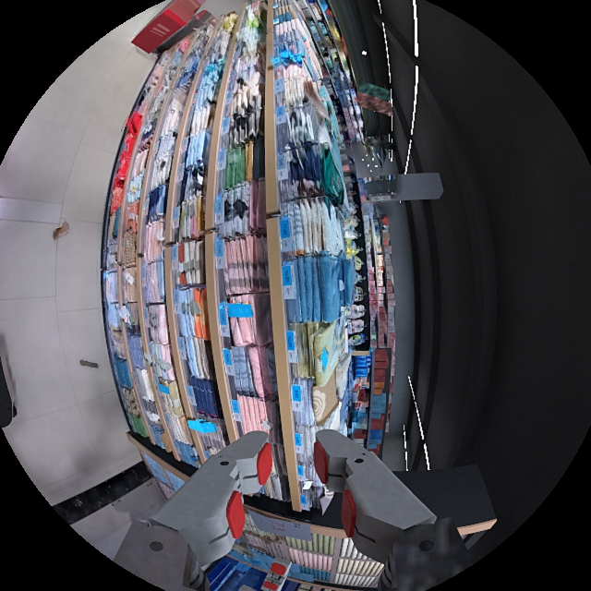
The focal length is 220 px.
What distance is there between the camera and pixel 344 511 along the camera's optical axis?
78 millimetres

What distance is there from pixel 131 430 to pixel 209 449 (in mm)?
856

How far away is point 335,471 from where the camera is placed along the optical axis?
4.57 inches

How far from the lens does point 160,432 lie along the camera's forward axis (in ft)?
3.274

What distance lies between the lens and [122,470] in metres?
0.958

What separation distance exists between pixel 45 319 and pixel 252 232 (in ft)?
4.614

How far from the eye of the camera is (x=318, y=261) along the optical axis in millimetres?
605

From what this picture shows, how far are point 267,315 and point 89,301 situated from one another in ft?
4.296

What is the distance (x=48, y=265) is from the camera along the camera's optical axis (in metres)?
0.739

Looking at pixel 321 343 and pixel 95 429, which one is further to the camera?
pixel 95 429

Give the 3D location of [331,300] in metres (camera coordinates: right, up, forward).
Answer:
(0.099, -0.014, 0.614)

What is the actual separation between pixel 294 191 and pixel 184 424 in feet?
3.832

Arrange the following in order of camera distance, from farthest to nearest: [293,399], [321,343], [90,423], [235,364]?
1. [90,423]
2. [235,364]
3. [293,399]
4. [321,343]

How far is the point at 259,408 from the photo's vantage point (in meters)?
0.741

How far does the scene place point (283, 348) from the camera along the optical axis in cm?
62.2

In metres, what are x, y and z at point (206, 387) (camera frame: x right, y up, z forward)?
(-0.369, -0.380, 0.816)

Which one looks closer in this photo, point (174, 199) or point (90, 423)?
point (174, 199)
